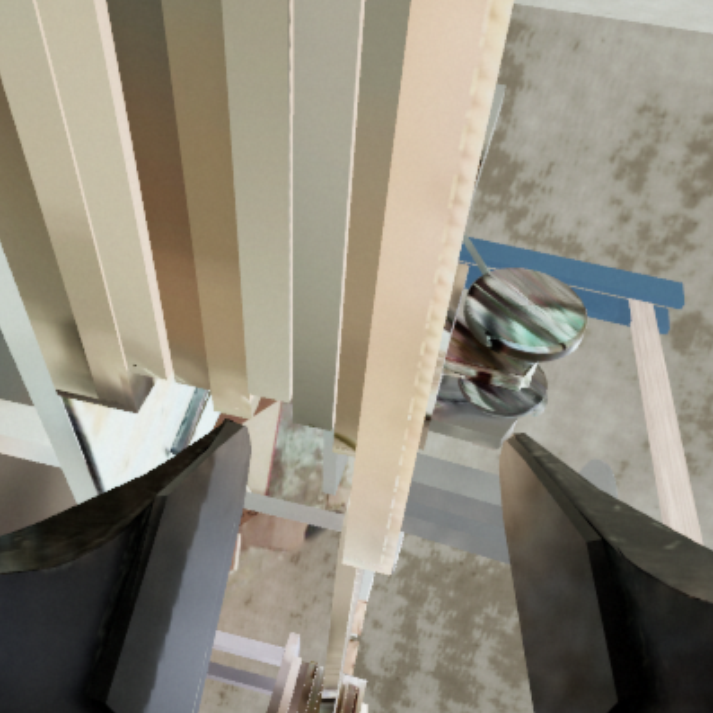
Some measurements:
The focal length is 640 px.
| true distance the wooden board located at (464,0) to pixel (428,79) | 12 mm |
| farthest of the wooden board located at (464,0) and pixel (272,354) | Pixel (272,354) |
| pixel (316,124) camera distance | 152 mm |
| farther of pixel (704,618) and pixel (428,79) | Pixel (428,79) |
